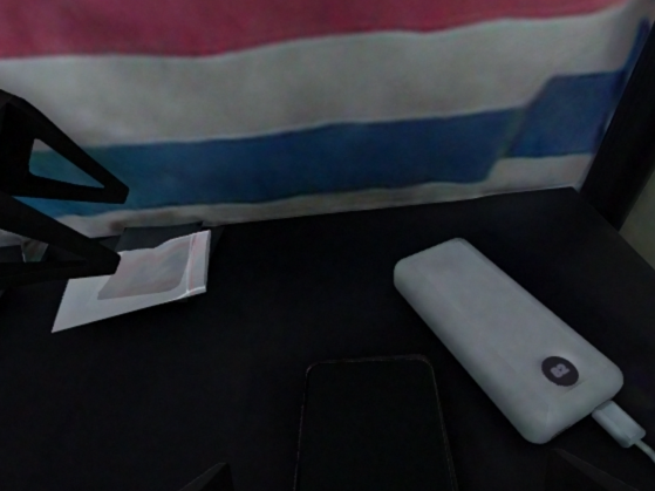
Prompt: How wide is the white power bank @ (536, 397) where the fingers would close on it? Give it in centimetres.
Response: Around 6.5 cm, I'd say.

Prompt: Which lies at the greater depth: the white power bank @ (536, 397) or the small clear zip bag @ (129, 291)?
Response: I think the small clear zip bag.

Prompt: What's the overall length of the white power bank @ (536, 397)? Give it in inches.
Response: Roughly 5.6 in at its longest.

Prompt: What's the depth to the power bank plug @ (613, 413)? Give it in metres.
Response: It's roughly 0.197 m from the lens.

